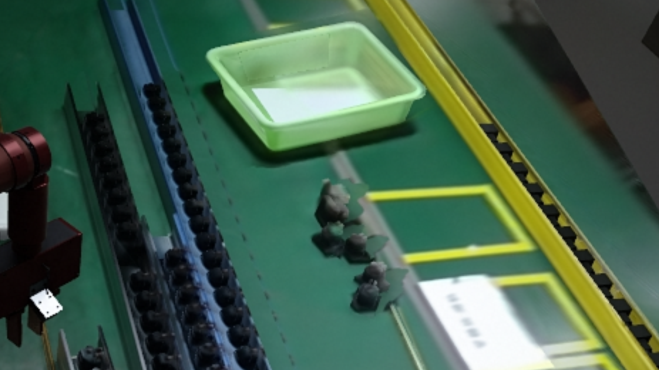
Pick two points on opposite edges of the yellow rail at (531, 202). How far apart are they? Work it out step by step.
Real span ≈ 7.9 cm
Edges: (515, 214), (549, 189)
Span in the image = √((549 - 515)² + (214 - 189)²) = 42 px
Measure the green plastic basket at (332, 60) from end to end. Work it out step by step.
Real span ≈ 35.8 cm
Edges: (230, 103), (402, 64)
Span in the image = √((402 - 230)² + (103 - 64)²) = 176 px
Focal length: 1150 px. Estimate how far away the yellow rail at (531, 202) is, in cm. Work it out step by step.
Depth = focal length × real span / span in the image = 1150 × 7.9 / 42 = 216.3 cm
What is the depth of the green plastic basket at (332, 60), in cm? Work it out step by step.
Depth = focal length × real span / span in the image = 1150 × 35.8 / 176 = 233.9 cm
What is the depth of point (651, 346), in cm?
192.1
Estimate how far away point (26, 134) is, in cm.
130.2
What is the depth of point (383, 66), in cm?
232.0
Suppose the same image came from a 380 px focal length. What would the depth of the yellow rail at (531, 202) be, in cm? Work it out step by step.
Depth = focal length × real span / span in the image = 380 × 7.9 / 42 = 71.5 cm
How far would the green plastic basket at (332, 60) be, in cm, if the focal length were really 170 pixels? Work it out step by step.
Depth = focal length × real span / span in the image = 170 × 35.8 / 176 = 34.6 cm
